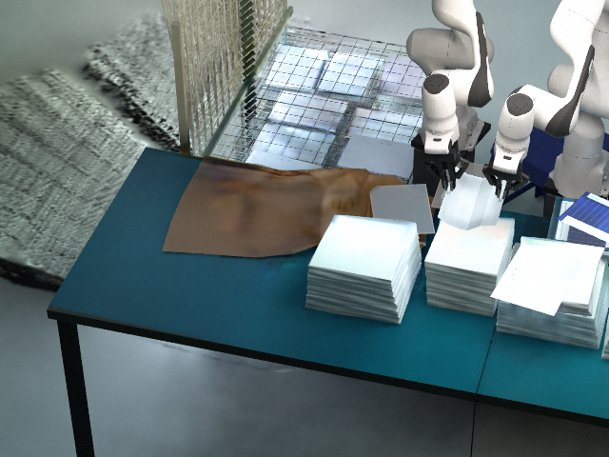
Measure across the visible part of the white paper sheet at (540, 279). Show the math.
Real size: about 17.3 cm
Edges: (506, 269), (568, 288)
Apparent size = sqrt((568 - 506)^2 + (288 - 269)^2) = 65 px
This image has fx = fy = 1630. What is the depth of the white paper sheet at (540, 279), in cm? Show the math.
Depth = focal length * real size / apparent size = 1630 * 17.3 / 65 = 433.8 cm
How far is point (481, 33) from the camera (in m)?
4.350
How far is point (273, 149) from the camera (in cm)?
528.6
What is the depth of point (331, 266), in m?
4.326
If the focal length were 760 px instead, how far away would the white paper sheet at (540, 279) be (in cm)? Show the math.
Depth = focal length * real size / apparent size = 760 * 17.3 / 65 = 202.3 cm
